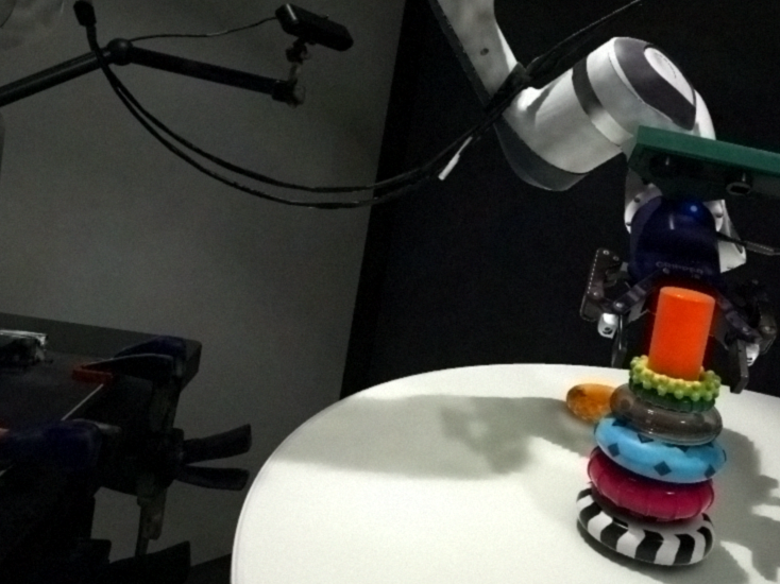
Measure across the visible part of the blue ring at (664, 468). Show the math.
Real size ~ 9.3 cm
Edges: (594, 435), (721, 469)
Size in pixels = sqrt((721 - 594)**2 + (469 - 435)**2) = 131 px
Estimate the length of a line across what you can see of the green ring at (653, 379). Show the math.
Real size ~ 6.6 cm
Edges: (629, 371), (719, 388)
Size in pixels = sqrt((719 - 629)**2 + (388 - 371)**2) = 92 px
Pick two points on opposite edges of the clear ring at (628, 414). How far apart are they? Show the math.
Real size ~ 8.0 cm
Edges: (610, 403), (720, 432)
Size in pixels = sqrt((720 - 610)**2 + (432 - 403)**2) = 114 px
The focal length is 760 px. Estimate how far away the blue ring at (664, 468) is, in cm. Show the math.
Depth = focal length * real size / size in pixels = 760 * 9.3 / 131 = 54.0 cm
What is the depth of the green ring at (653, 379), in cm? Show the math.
Depth = focal length * real size / size in pixels = 760 * 6.6 / 92 = 54.5 cm
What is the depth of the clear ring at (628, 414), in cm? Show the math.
Depth = focal length * real size / size in pixels = 760 * 8.0 / 114 = 53.3 cm
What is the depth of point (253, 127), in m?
2.017
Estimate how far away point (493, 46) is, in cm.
74.2
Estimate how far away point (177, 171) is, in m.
1.889
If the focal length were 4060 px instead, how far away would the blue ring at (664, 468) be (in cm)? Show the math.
Depth = focal length * real size / size in pixels = 4060 * 9.3 / 131 = 288.2 cm
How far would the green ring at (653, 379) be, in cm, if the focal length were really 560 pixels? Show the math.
Depth = focal length * real size / size in pixels = 560 * 6.6 / 92 = 40.2 cm
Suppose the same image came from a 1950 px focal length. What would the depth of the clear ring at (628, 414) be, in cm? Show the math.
Depth = focal length * real size / size in pixels = 1950 * 8.0 / 114 = 136.8 cm
